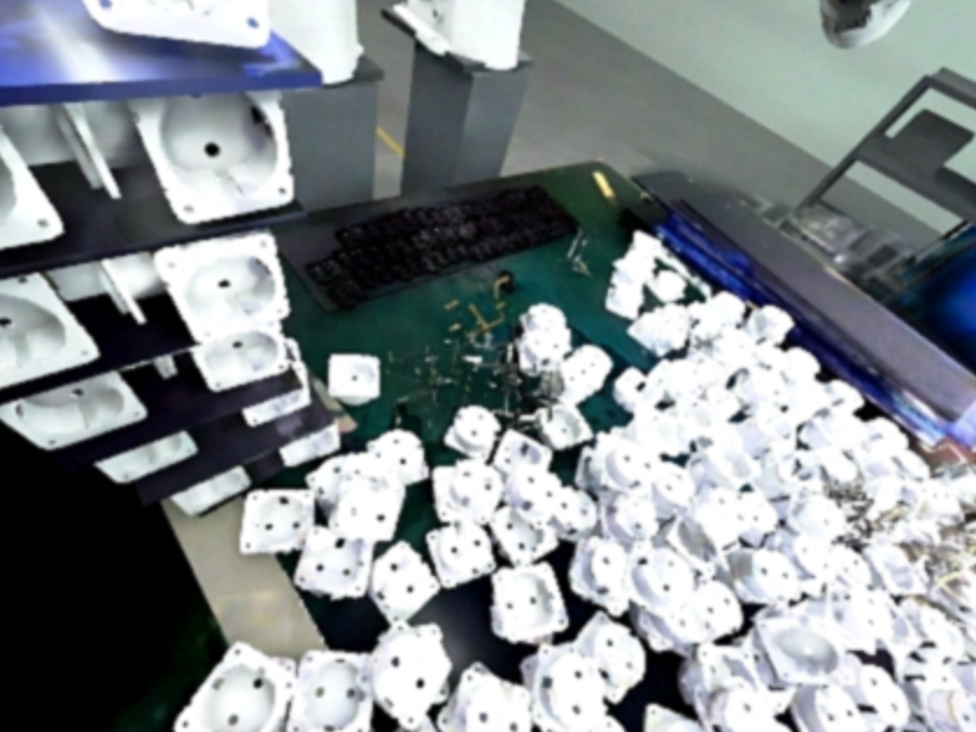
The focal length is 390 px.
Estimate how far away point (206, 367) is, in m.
0.21
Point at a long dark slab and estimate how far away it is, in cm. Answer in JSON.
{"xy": [755, 238], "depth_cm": 57.7}
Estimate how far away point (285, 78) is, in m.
0.12
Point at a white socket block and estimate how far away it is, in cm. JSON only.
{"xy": [397, 600], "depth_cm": 27.2}
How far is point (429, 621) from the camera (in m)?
0.29
